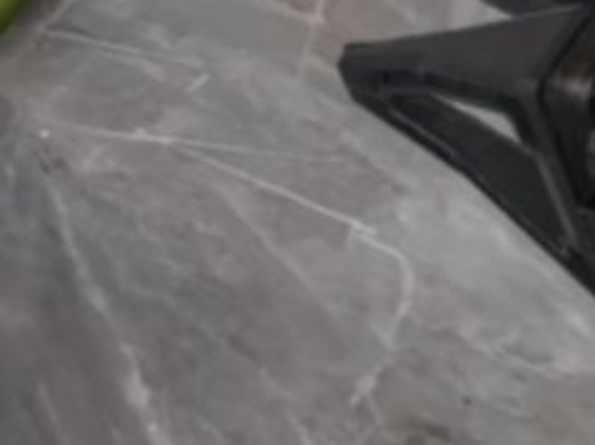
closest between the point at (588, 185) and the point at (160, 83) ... the point at (588, 185)
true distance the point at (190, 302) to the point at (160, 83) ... 9.6 cm
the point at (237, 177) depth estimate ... 67.4 cm
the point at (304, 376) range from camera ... 63.1 cm
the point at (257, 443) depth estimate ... 62.0 cm
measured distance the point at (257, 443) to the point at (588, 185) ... 30.0 cm
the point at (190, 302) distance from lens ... 64.9 cm
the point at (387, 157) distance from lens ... 67.3 cm
